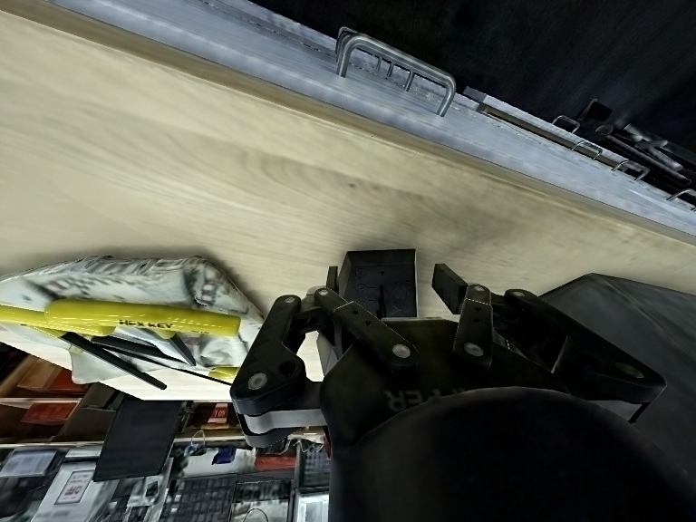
The image puts point (x=268, y=434) at a depth of 3 inches.
The Euclidean distance from point (x=417, y=156) to point (x=317, y=280) measures 5 inches.
The image puts point (x=454, y=308) at a depth of 5 inches.
